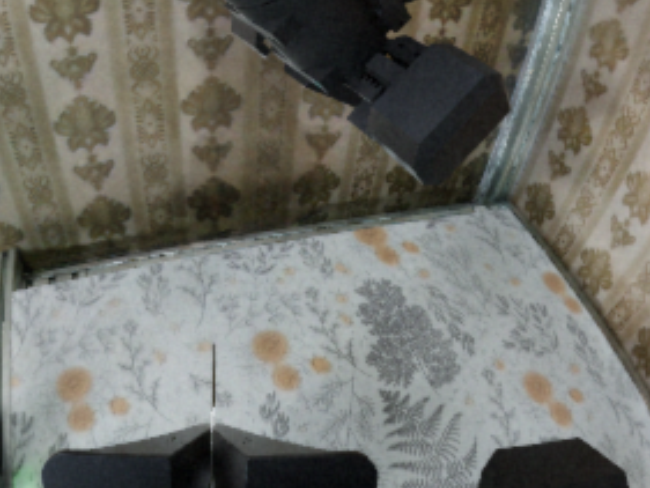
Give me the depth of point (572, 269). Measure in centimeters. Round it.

68

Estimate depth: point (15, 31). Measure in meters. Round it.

0.38

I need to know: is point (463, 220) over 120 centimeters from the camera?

No.

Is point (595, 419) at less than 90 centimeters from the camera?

Yes.

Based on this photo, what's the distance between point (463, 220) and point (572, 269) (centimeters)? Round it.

18

